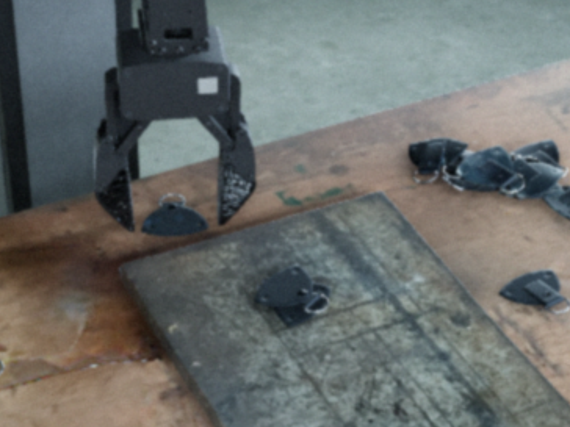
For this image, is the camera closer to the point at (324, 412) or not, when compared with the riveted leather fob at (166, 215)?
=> yes
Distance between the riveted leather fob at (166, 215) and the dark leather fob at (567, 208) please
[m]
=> 0.325 m
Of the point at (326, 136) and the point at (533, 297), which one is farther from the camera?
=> the point at (326, 136)
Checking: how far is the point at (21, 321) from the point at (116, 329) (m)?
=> 0.070 m
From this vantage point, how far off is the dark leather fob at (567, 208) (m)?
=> 1.219 m
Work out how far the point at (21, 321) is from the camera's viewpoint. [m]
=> 1.101 m
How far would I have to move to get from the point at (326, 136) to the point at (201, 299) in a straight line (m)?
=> 0.258 m
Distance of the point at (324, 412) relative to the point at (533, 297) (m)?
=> 0.211 m
